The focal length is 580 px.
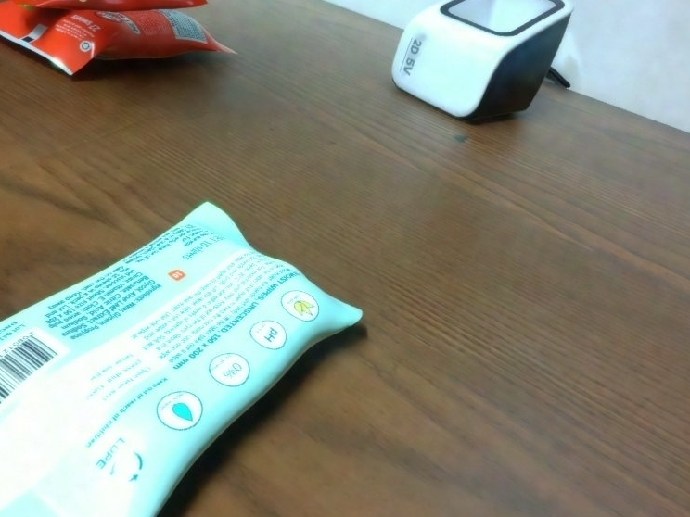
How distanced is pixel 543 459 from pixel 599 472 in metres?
0.019

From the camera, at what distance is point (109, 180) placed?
0.872 ft

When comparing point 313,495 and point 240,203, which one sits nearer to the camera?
point 313,495

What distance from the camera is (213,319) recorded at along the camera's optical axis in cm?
17.5

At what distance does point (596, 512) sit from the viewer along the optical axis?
17.6cm

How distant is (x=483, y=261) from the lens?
0.930 ft

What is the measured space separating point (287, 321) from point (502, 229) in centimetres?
17.6

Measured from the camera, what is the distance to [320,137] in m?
0.365

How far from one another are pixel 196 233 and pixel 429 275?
108 millimetres

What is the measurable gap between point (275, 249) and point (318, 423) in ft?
0.305

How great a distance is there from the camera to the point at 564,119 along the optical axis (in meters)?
0.527

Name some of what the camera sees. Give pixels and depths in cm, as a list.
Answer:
- red packet (157, 38): 38.9 cm
- barcode scanner (503, 28): 50.2 cm

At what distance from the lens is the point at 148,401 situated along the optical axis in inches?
5.67

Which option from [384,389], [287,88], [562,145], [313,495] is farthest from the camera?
[562,145]

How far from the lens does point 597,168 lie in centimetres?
43.6

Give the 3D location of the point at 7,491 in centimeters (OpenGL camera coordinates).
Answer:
(-7.6, -5.2, -12.9)

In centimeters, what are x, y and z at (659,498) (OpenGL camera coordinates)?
(9.8, -7.5, -18.7)

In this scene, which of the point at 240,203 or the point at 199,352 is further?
the point at 240,203
